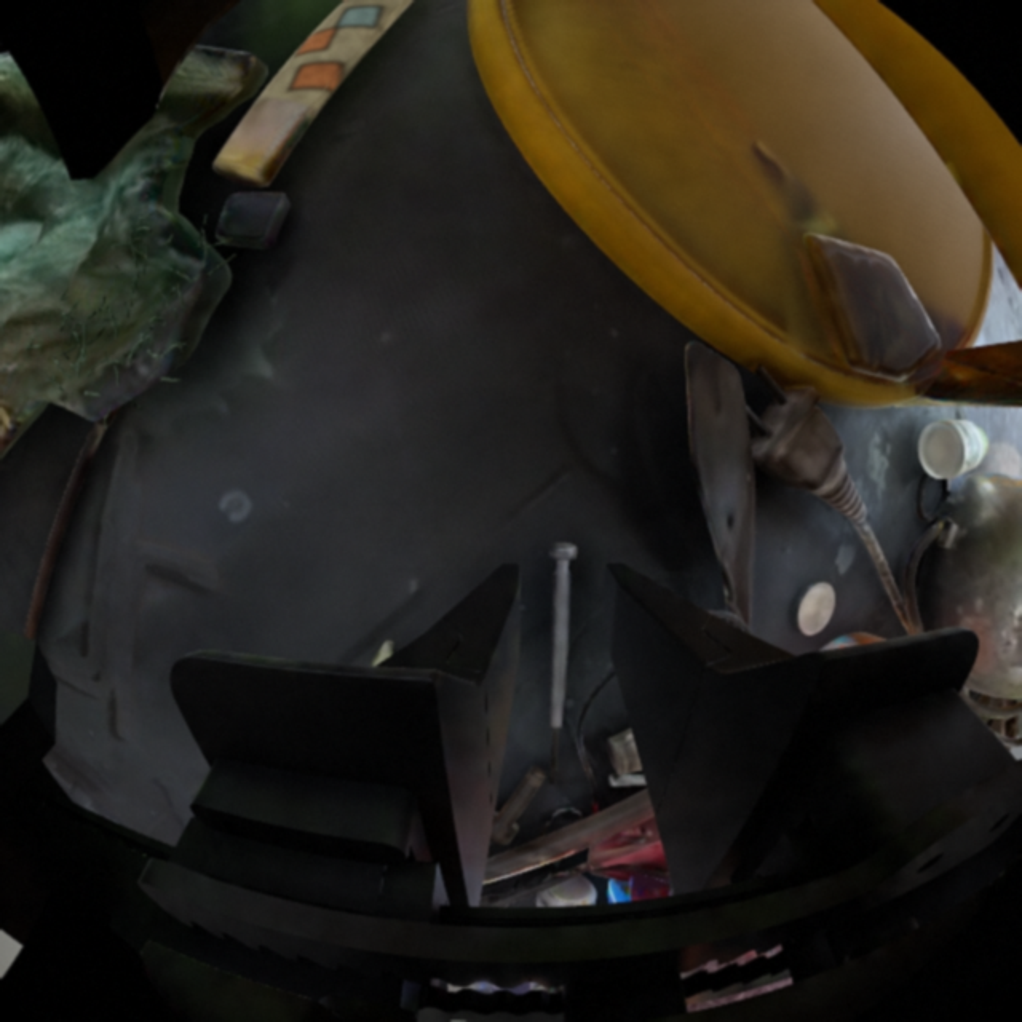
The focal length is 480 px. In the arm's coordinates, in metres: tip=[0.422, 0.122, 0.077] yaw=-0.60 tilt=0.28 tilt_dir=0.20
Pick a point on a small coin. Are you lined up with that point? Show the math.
Small coin: pixel (813, 615)
Spot straight below the gripper: (555, 578)
Offset right in the picture: about 0.094 m
Offset up in the picture: about -0.022 m
Picture right, in the arm's axes = (cos(yaw), sin(yaw)) = (cos(-0.60), sin(-0.60)) = (0.825, -0.565)
Picture up, in the arm's axes = (-sin(yaw), cos(yaw)) = (0.565, 0.825)
Move = offset right * picture right + offset up * picture up = 0.094 * (0.825, -0.565) + (-0.022) * (0.565, 0.825) = (0.065, -0.071) m
New position = tip + move = (0.422, 0.122) + (0.065, -0.071) = (0.487, 0.051) m
Length of the move = sqrt(0.065^2 + (-0.071)^2) = 0.096 m
Lined up (within 0.02 m)? 0.096 >= 0.02, so no
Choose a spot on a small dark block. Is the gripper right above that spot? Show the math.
Small dark block: pixel (257, 209)
Spot straight below the gripper: (555, 578)
Offset right in the picture: about -0.071 m
Offset up in the picture: about 0.090 m
Picture right, in the arm's axes = (cos(yaw), sin(yaw)) = (cos(-0.60), sin(-0.60)) = (0.825, -0.565)
Picture up, in the arm's axes = (-sin(yaw), cos(yaw)) = (0.565, 0.825)
Move = offset right * picture right + offset up * picture up = -0.071 * (0.825, -0.565) + 0.090 * (0.565, 0.825) = (-0.008, 0.114) m
New position = tip + move = (0.422, 0.122) + (-0.008, 0.114) = (0.414, 0.236) m
Length of the move = sqrt((-0.008)^2 + 0.114^2) = 0.114 m
Lined up (within 0.02 m)? 0.114 >= 0.02, so no
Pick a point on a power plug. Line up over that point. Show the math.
Power plug: pixel (780, 439)
Spot straight below the gripper: (555, 578)
Offset right in the picture: about 0.061 m
Offset up in the picture: about 0.035 m
Picture right, in the arm's axes = (cos(yaw), sin(yaw)) = (cos(-0.60), sin(-0.60)) = (0.825, -0.565)
Picture up, in the arm's axes = (-sin(yaw), cos(yaw)) = (0.565, 0.825)
Move = offset right * picture right + offset up * picture up = 0.061 * (0.825, -0.565) + 0.035 * (0.565, 0.825) = (0.070, -0.006) m
New position = tip + move = (0.422, 0.122) + (0.070, -0.006) = (0.492, 0.116) m
Length of the move = sqrt(0.070^2 + (-0.006)^2) = 0.070 m
Lined up before moving (within 0.02 m)? 0.070 >= 0.02, so no
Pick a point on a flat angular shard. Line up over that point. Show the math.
Flat angular shard: pixel (887, 332)
Spot straight below the gripper: (555, 578)
Offset right in the picture: about 0.097 m
Offset up in the picture: about 0.070 m
Picture right, in the arm's axes = (cos(yaw), sin(yaw)) = (cos(-0.60), sin(-0.60)) = (0.825, -0.565)
Picture up, in the arm's axes = (-sin(yaw), cos(yaw)) = (0.565, 0.825)
Move = offset right * picture right + offset up * picture up = 0.097 * (0.825, -0.565) + 0.070 * (0.565, 0.825) = (0.120, 0.003) m
New position = tip + move = (0.422, 0.122) + (0.120, 0.003) = (0.542, 0.125) m
Length of the move = sqrt(0.120^2 + 0.003^2) = 0.120 m
Lined up before moving (within 0.02 m)? 0.120 >= 0.02, so no
